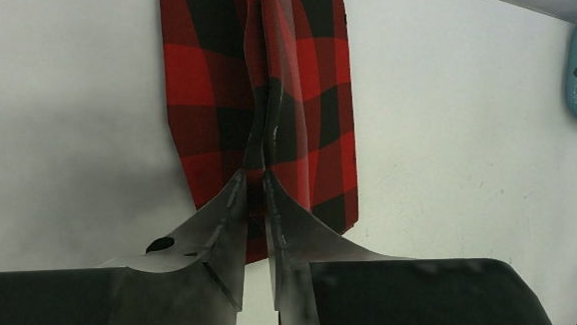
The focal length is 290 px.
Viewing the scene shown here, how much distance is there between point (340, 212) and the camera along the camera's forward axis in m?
0.244

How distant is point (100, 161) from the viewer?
0.164 metres

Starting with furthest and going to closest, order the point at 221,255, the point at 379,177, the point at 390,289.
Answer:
the point at 379,177, the point at 221,255, the point at 390,289

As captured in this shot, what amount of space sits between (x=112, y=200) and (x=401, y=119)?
0.288 meters

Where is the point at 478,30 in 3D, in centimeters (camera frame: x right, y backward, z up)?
(25.2, -40.0, 17.6)

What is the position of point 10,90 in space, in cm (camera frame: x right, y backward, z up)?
(-14.7, -13.8, 3.8)

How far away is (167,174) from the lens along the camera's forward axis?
0.615 ft

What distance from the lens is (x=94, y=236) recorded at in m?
0.166

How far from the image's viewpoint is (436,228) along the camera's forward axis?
38.2 cm

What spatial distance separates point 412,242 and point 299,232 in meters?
0.324

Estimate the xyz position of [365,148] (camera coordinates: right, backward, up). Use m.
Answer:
(0.077, -0.296, 0.014)

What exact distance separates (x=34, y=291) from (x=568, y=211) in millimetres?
898

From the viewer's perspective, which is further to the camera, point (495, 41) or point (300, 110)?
point (495, 41)

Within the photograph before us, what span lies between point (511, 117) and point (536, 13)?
18.4 centimetres

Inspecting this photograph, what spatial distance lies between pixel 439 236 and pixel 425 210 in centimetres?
5.1

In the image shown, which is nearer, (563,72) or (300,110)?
(300,110)

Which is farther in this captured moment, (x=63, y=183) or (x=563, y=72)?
(x=563, y=72)

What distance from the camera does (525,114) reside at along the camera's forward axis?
0.506m

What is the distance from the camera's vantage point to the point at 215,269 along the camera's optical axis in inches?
2.45

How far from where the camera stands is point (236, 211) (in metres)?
0.094

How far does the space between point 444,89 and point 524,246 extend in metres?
0.374

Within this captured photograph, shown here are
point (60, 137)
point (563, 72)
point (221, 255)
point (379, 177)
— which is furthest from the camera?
point (563, 72)

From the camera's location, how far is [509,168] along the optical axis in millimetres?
488
